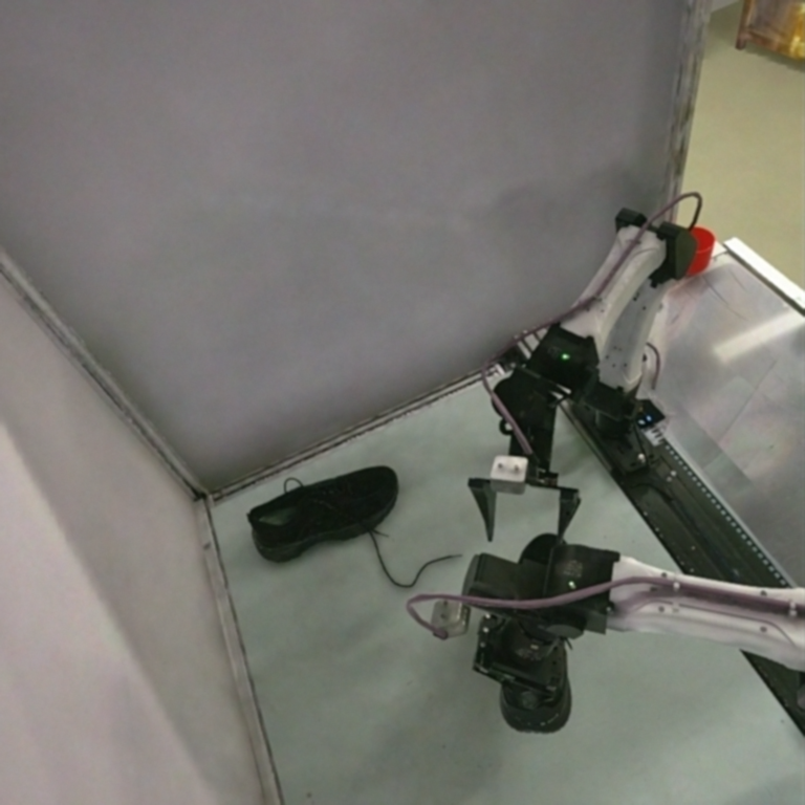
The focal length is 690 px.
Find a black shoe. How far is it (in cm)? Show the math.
Position in the image: (297, 529)
Opposite edges: (252, 537), (399, 486)
Size in the image = √((399 - 252)² + (537 - 486)²) = 156 px
Real size ≈ 27.3 cm
Distance = focal length · real size / size in the image = 690 · 27.3 / 156 = 120.8 cm
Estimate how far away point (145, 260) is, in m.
1.002
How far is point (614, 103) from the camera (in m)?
1.135
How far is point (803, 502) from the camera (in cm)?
112.4
